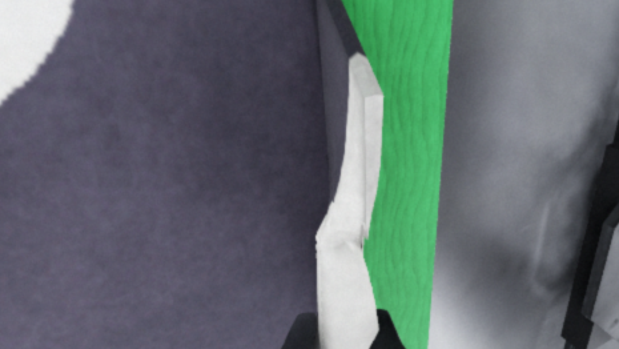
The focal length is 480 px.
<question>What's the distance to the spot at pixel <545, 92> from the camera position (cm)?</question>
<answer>About 30.7 centimeters from the camera.</answer>
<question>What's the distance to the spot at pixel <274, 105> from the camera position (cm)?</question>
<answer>About 14.4 centimeters from the camera.</answer>
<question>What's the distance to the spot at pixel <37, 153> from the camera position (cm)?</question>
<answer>About 12.5 centimeters from the camera.</answer>
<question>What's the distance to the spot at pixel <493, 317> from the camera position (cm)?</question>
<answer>About 38.9 centimeters from the camera.</answer>
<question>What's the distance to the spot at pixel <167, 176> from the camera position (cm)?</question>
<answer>About 14.1 centimeters from the camera.</answer>
